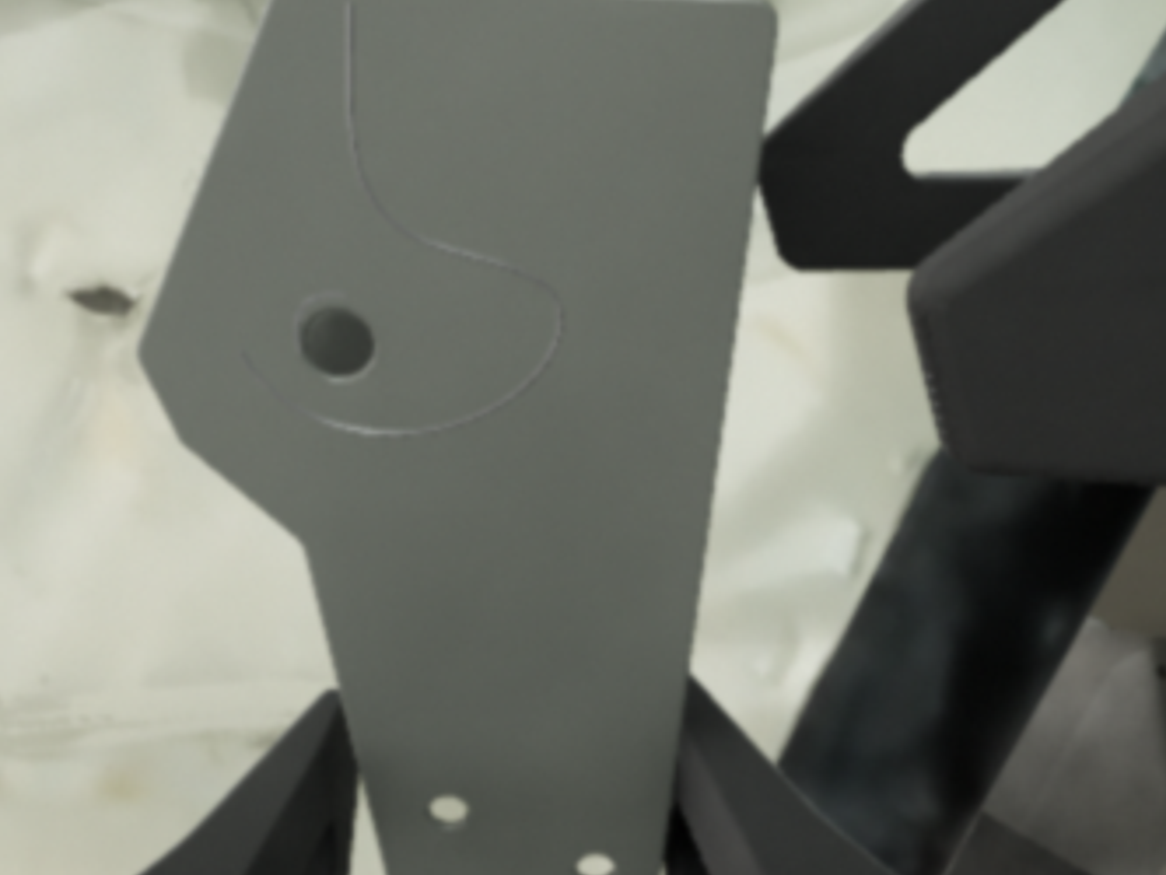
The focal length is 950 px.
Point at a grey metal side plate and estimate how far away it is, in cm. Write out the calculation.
Pixel: (533, 453)
Opposite edges: (161, 403), (713, 479)
Size in pixels = √((713 − 161)² + (479 − 403)²) = 557 px
Actual size ≈ 4.7 cm
Depth = focal length × actual size / size in pixels = 950 × 4.7 / 557 = 8.0 cm
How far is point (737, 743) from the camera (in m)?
0.088
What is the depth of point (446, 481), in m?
0.082
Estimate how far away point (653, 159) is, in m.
0.070
